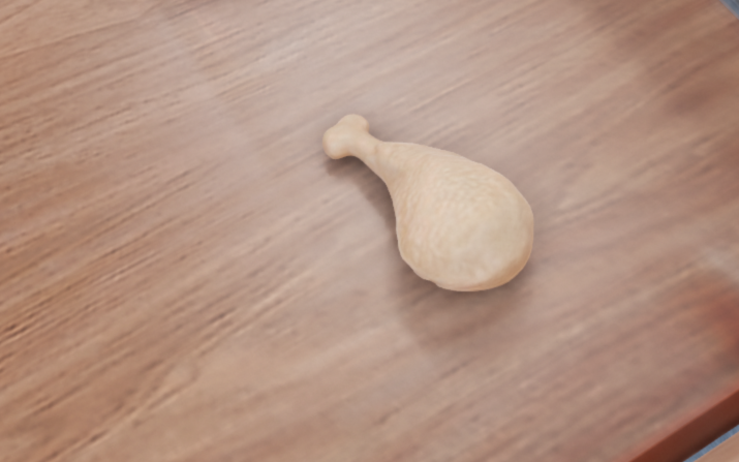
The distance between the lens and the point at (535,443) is 291 millimetres.
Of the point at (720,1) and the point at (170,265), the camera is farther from the point at (720,1).
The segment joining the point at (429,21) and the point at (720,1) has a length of 125 millimetres.
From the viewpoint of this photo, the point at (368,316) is 312 millimetres away.
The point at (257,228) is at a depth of 329 millimetres.
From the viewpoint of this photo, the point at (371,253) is 323 millimetres away.
